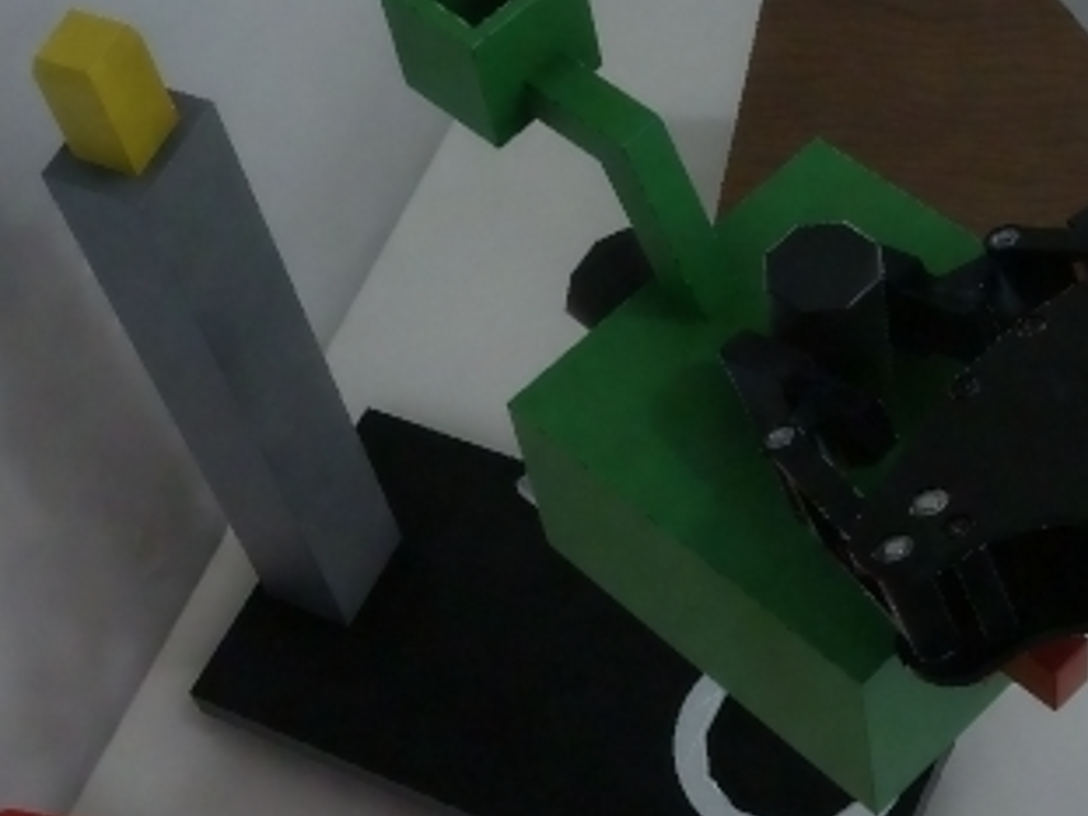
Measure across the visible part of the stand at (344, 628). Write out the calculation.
True size ≈ 10.9 cm
Edge pixels: (252, 734), (498, 452)
Size in pixels = √((498 - 252)² + (734 - 452)²) = 374 px
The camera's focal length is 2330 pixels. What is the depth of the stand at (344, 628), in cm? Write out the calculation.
Distance from the camera = focal length × true size / size in pixels = 2330 × 10.9 / 374 = 67.9 cm
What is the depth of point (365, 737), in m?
0.638
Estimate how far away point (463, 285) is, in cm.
74.0
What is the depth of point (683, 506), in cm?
42.1
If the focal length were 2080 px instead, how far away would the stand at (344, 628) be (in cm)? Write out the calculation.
Distance from the camera = focal length × true size / size in pixels = 2080 × 10.9 / 374 = 60.6 cm
